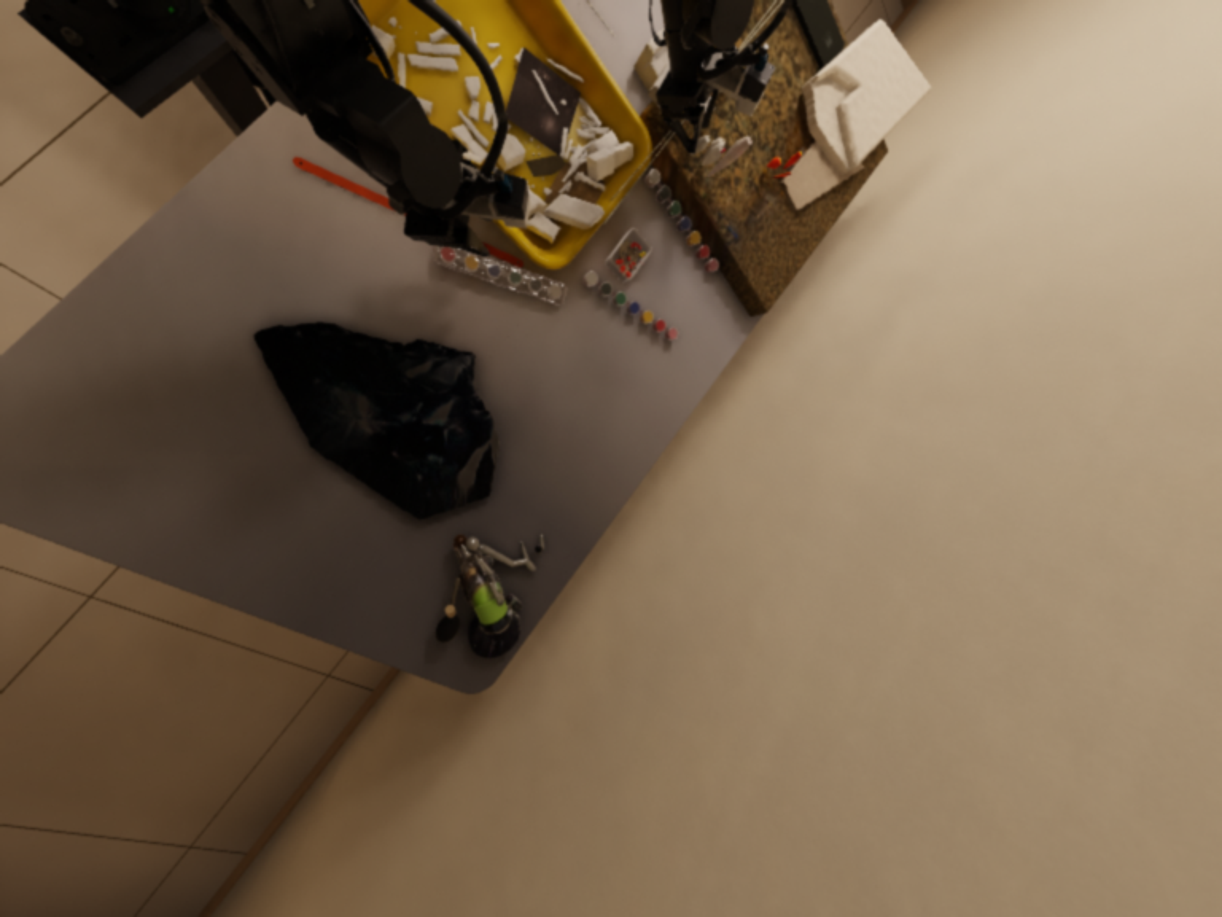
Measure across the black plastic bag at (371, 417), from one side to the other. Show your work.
Physical size ≈ 21.2 cm
Opposite edges: (360, 480), (385, 339)
Apparent size = √((385 - 360)² + (480 - 339)²) = 143 px
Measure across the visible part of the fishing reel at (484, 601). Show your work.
Physical size ≈ 18.7 cm
Opposite edges: (475, 652), (495, 551)
Apparent size = √((495 - 475)² + (652 - 551)²) = 103 px
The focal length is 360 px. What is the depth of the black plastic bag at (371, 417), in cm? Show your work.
Depth = focal length × physical size / apparent size = 360 × 21.2 / 143 = 53.4 cm
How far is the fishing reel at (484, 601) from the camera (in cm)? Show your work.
Depth = focal length × physical size / apparent size = 360 × 18.7 / 103 = 65.4 cm
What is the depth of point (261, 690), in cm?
121.7
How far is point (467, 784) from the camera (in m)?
0.71
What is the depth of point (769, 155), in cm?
70.3
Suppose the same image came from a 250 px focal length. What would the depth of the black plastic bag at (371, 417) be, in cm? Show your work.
Depth = focal length × physical size / apparent size = 250 × 21.2 / 143 = 37.1 cm
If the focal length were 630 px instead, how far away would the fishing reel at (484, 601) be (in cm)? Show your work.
Depth = focal length × physical size / apparent size = 630 × 18.7 / 103 = 114.4 cm
